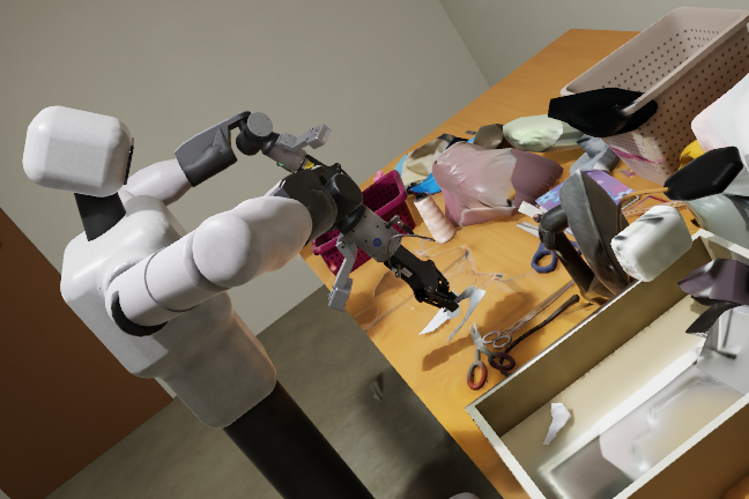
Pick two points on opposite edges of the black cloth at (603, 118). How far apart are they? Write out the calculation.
True size ≈ 8.6 cm
Edges: (599, 89), (607, 137)
Size in pixels = √((607 − 599)² + (137 − 89)²) = 49 px
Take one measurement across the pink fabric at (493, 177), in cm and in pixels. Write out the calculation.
True size ≈ 25.4 cm
Edges: (440, 188), (558, 164)
Size in pixels = √((558 − 440)² + (188 − 164)²) = 120 px
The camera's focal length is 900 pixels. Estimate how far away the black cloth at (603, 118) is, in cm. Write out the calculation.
Distance = focal length × true size ÷ size in pixels = 900 × 8.6 ÷ 49 = 158.0 cm
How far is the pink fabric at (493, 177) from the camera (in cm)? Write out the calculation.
Distance = focal length × true size ÷ size in pixels = 900 × 25.4 ÷ 120 = 190.5 cm
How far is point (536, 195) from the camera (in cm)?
185.2
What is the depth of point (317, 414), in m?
3.295
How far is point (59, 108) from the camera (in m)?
1.429
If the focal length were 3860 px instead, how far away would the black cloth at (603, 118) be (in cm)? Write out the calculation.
Distance = focal length × true size ÷ size in pixels = 3860 × 8.6 ÷ 49 = 677.5 cm
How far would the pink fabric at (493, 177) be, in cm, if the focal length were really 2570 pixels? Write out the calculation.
Distance = focal length × true size ÷ size in pixels = 2570 × 25.4 ÷ 120 = 544.0 cm
